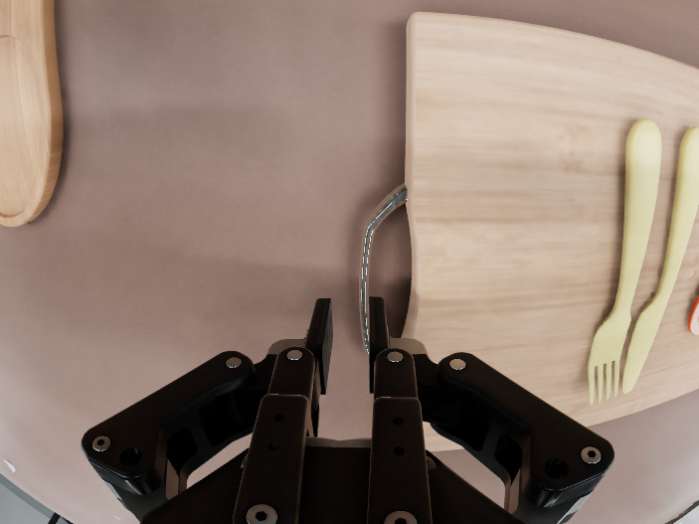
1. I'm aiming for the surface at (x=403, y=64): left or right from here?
right
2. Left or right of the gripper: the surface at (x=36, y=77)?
left
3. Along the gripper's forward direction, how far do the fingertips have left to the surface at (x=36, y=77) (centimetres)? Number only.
1.6
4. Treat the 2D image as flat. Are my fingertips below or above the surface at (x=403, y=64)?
below
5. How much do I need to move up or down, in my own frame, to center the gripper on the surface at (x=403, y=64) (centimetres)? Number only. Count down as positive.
-10.6
